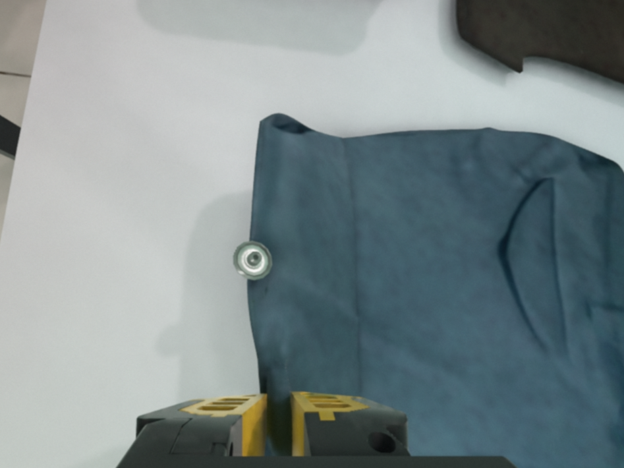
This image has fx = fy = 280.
> Determine the distance from the spot at column 482, row 15 to the spot at column 78, row 462. [centimeters] Number only.
45.4
> What distance is the spot at column 298, row 116 from the camera at? [centimeters] Number only.
22.3
> Can you estimate how far the spot at column 278, row 151 is from the spot at column 539, row 246? [centimeters] Number only.
21.7
> What's the camera's distance to the spot at column 278, row 151? [centimeters] Number only.
14.6
